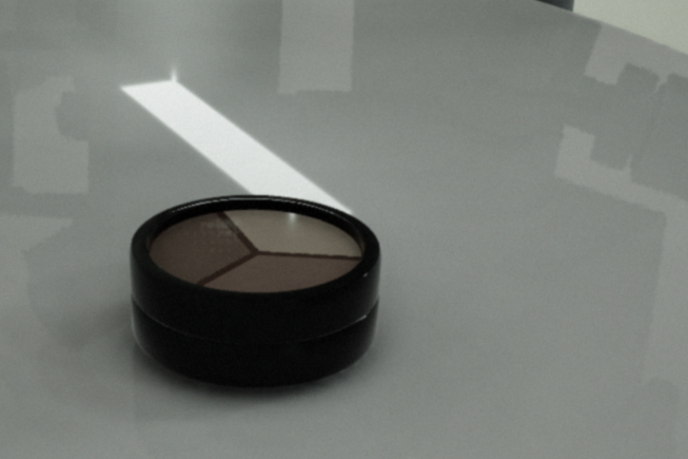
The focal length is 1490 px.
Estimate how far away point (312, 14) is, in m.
0.51
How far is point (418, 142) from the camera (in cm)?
40.5
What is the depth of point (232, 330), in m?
0.28
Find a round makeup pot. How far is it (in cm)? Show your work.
Position in the image: (275, 253)
Opposite edges: (130, 291), (379, 291)
Apparent span = 379 − 130 = 249 px
Actual span ≈ 4.8 cm
Depth = focal length × actual span ÷ apparent span = 1490 × 4.8 ÷ 249 = 28.7 cm
